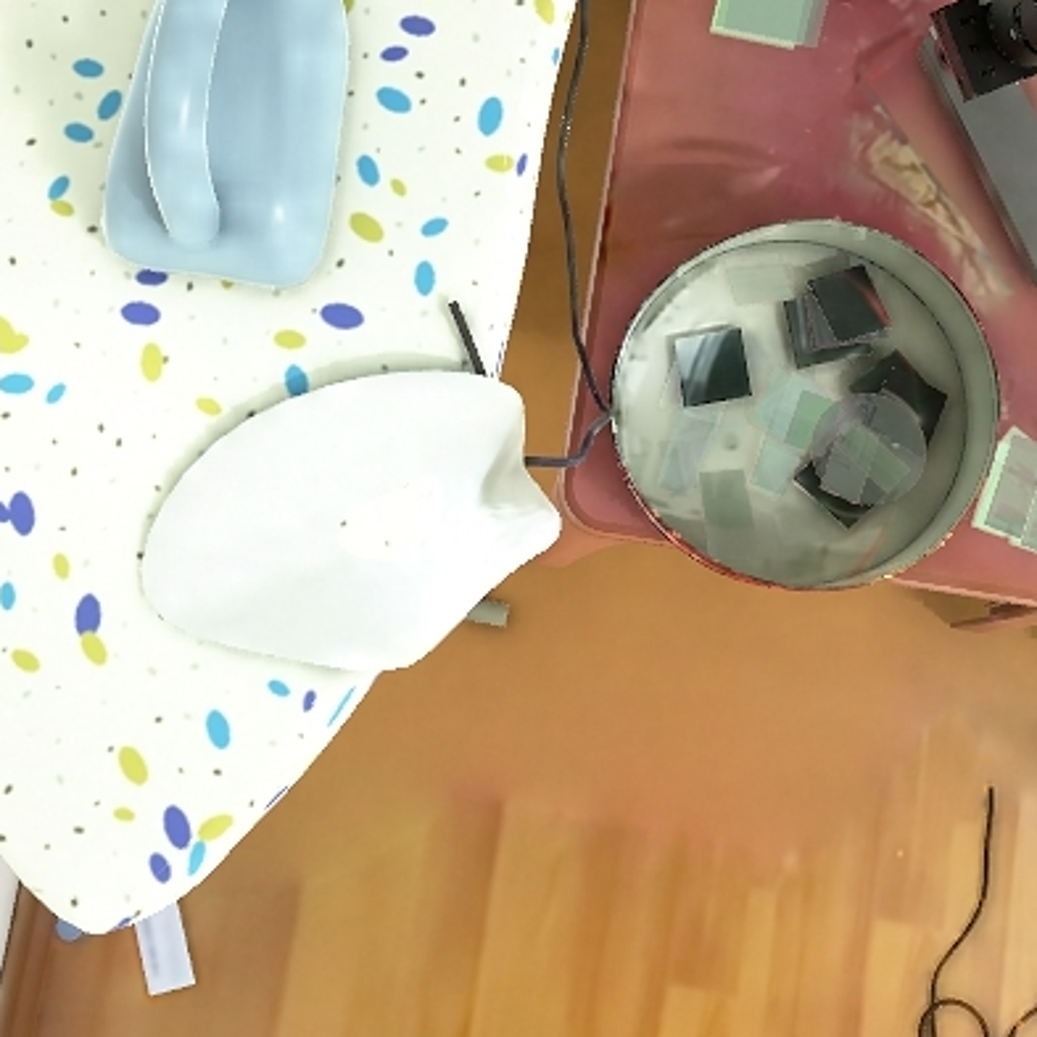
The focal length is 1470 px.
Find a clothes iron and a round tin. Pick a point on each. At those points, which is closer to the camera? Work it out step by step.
Clothes iron: at (220, 122), depth ≈ 78.6 cm
Round tin: at (790, 536), depth ≈ 107.7 cm
Depths: 78.6 < 107.7
Closer: clothes iron
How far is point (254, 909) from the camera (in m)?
1.60
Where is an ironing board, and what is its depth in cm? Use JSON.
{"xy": [106, 492], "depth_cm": 81.6}
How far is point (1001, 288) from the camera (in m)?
1.11
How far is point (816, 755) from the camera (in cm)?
159.3
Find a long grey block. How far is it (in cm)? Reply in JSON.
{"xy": [1006, 138], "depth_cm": 111.0}
